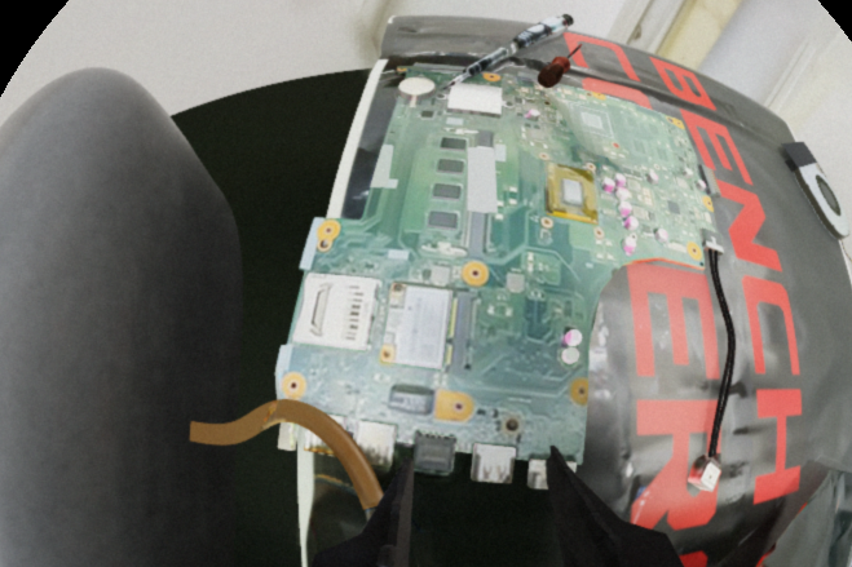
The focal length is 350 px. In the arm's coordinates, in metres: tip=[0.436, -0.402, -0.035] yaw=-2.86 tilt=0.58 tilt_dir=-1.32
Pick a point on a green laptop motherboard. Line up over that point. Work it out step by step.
Green laptop motherboard: pixel (502, 331)
Going straight down, the gripper lands at: (466, 445)
Offset right in the picture ≈ 0.014 m
Offset up in the picture ≈ 0.040 m
Picture right, in the arm's axes = (cos(yaw), sin(yaw)) = (cos(-2.86), sin(-2.86)) = (-0.961, -0.278)
Picture up, in the arm's axes = (-sin(yaw), cos(yaw)) = (0.278, -0.961)
Move = offset right × picture right + offset up × picture up = 0.014 × (-0.961, -0.278) + 0.040 × (0.278, -0.961) = (-0.002, -0.042) m
Goal = tip + move = (0.436, -0.402) + (-0.002, -0.042) = (0.434, -0.444) m
Length of the move = √((-0.002)² + (-0.042)²) = 0.042 m
Already lined up (within 0.02 m)? 0.042 ≥ 0.02, so no
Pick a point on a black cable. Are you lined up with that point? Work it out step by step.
Black cable: pixel (710, 475)
Going straight down, the gripper lands at: (466, 445)
Offset right in the picture ≈ 0.104 m
Offset up in the picture ≈ -0.023 m
Picture right, in the arm's axes = (cos(yaw), sin(yaw)) = (cos(-2.86), sin(-2.86)) = (-0.961, -0.278)
Picture up, in the arm's axes = (-sin(yaw), cos(yaw)) = (0.278, -0.961)
Move = offset right × picture right + offset up × picture up = 0.104 × (-0.961, -0.278) + (-0.023) × (0.278, -0.961) = (-0.106, -0.007) m
Goal = tip + move = (0.436, -0.402) + (-0.106, -0.007) = (0.330, -0.409) m
Length of the move = √((-0.106)² + (-0.007)²) = 0.106 m
Lined up (within 0.02 m)? 0.106 ≥ 0.02, so no
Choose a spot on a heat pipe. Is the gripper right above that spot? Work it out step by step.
Heat pipe: pixel (260, 422)
Going straight down, the gripper lands at: (466, 445)
Offset right in the picture ≈ -0.072 m
Offset up in the picture ≈ 0.005 m
Picture right, in the arm's axes = (cos(yaw), sin(yaw)) = (cos(-2.86), sin(-2.86)) = (-0.961, -0.278)
Picture up, in the arm's axes = (-sin(yaw), cos(yaw)) = (0.278, -0.961)
Move = offset right × picture right + offset up × picture up = -0.072 × (-0.961, -0.278) + 0.005 × (0.278, -0.961) = (0.071, 0.015) m
Goal = tip + move = (0.436, -0.402) + (0.071, 0.015) = (0.507, -0.387) m
Length of the move = √(0.071² + 0.015²) = 0.073 m
Lined up (within 0.02 m)? 0.073 ≥ 0.02, so no
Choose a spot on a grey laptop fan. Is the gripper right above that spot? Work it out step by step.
Grey laptop fan: pixel (793, 164)
Going straight down, the gripper lands at: (466, 445)
Offset right in the picture ≈ 0.307 m
Offset up in the picture ≈ 0.198 m
Picture right, in the arm's axes = (cos(yaw), sin(yaw)) = (cos(-2.86), sin(-2.86)) = (-0.961, -0.278)
Picture up, in the arm's axes = (-sin(yaw), cos(yaw)) = (0.278, -0.961)
Move = offset right × picture right + offset up × picture up = 0.307 × (-0.961, -0.278) + 0.198 × (0.278, -0.961) = (-0.240, -0.276) m
Goal = tip + move = (0.436, -0.402) + (-0.240, -0.276) = (0.196, -0.678) m
Length of the move = √((-0.240)² + (-0.276)²) = 0.366 m
Lined up (within 0.02 m)? 0.366 ≥ 0.02, so no
